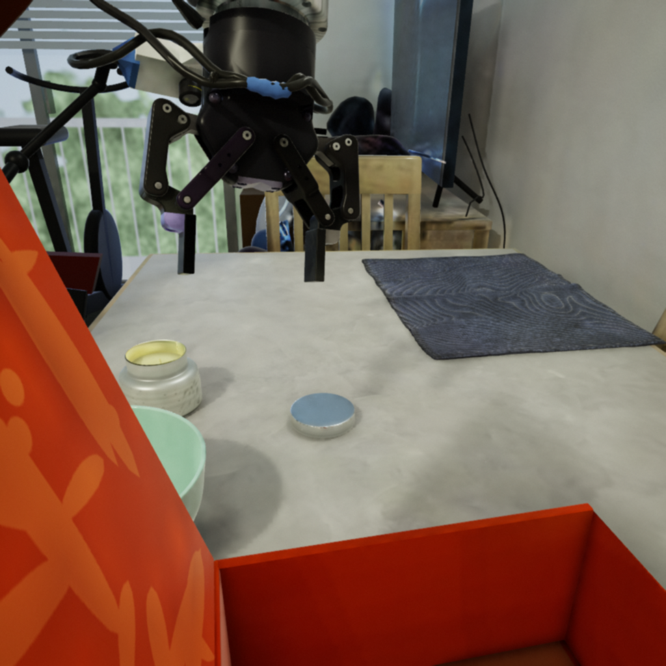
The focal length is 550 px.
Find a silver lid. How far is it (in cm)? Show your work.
Location: (318, 417)
Edge pixels: (290, 415), (354, 415)
Span in pixels = 354 - 290 = 64 px
Physical span ~ 6.2 cm
Depth = focal length * physical span / span in pixels = 550 * 6.2 / 64 = 53.3 cm
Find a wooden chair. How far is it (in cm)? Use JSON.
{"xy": [395, 168], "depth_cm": 142.9}
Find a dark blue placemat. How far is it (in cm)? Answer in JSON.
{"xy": [528, 291], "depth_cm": 88.3}
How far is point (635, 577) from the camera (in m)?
0.26
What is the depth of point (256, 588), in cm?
26.1
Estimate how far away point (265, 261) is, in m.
1.04
